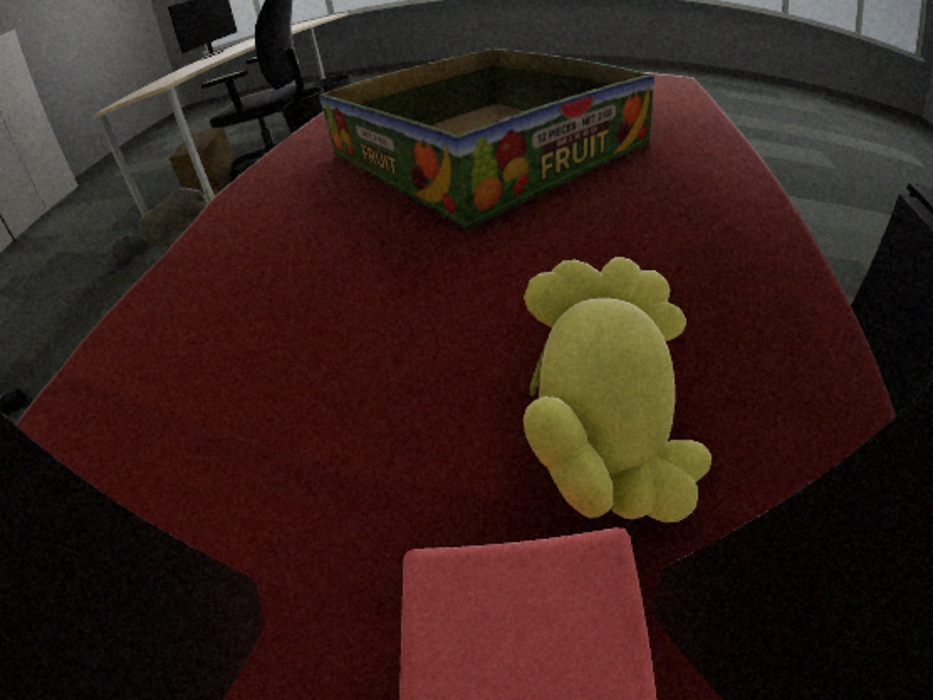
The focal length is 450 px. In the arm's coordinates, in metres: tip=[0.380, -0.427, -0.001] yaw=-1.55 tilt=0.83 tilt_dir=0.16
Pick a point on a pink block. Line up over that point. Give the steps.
Pink block: at (564, 685)
Where the gripper would land: (476, 632)
Error right in the image ~ 0.021 m
Error up in the image ~ -0.016 m
Image right, in the arm's axes = (cos(yaw), sin(yaw)) = (cos(-1.55), sin(-1.55)) = (0.021, -1.000)
Image up, in the arm's axes = (-sin(yaw), cos(yaw)) = (1.000, 0.021)
Move = error right * image right + error up * image up = 0.021 * (0.021, -1.000) + (-0.016) * (1.000, 0.021) = (-0.016, -0.021) m
Goal = tip + move = (0.380, -0.427) + (-0.016, -0.021) = (0.364, -0.448) m
Distance to move = sqrt((-0.016)**2 + (-0.021)**2) = 0.026 m
Lined up to begin with (within 0.02 m)? 0.026 >= 0.02, so no
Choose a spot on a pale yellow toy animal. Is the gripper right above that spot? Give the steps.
Pale yellow toy animal: at (591, 433)
Where the gripper would land: (476, 632)
Error right in the image ~ 0.043 m
Error up in the image ~ 0.065 m
Image right, in the arm's axes = (cos(yaw), sin(yaw)) = (cos(-1.55), sin(-1.55)) = (0.021, -1.000)
Image up, in the arm's axes = (-sin(yaw), cos(yaw)) = (1.000, 0.021)
Move = error right * image right + error up * image up = 0.043 * (0.021, -1.000) + 0.065 * (1.000, 0.021) = (0.066, -0.042) m
Goal = tip + move = (0.380, -0.427) + (0.066, -0.042) = (0.446, -0.469) m
Distance to move = sqrt(0.066**2 + (-0.042)**2) = 0.078 m
Lined up (within 0.02 m)? 0.078 >= 0.02, so no
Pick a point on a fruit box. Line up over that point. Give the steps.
Fruit box: at (510, 118)
Where the gripper would land: (476, 632)
Error right in the image ~ 0.050 m
Error up in the image ~ 0.297 m
Image right, in the arm's axes = (cos(yaw), sin(yaw)) = (cos(-1.55), sin(-1.55)) = (0.021, -1.000)
Image up, in the arm's axes = (-sin(yaw), cos(yaw)) = (1.000, 0.021)
Move = error right * image right + error up * image up = 0.050 * (0.021, -1.000) + 0.297 * (1.000, 0.021) = (0.298, -0.044) m
Goal = tip + move = (0.380, -0.427) + (0.298, -0.044) = (0.678, -0.471) m
Distance to move = sqrt(0.298**2 + (-0.044)**2) = 0.301 m
Lined up to begin with (within 0.02 m)? 0.301 >= 0.02, so no
